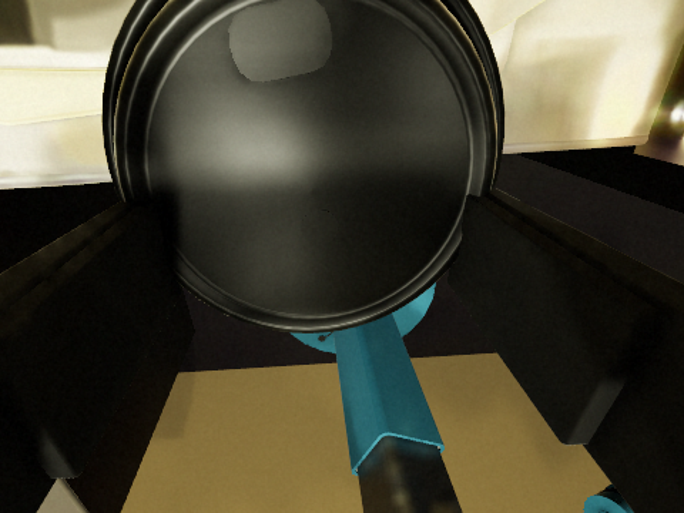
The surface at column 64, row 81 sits 11.9 in from the camera.
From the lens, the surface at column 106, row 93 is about 2.5 in away.
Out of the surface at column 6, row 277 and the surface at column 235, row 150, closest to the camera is the surface at column 6, row 277.
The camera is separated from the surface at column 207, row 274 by 2.8 in.
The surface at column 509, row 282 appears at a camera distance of 2.2 in.
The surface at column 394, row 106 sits 2.4 in from the camera.
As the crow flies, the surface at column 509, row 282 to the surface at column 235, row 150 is 2.1 in.
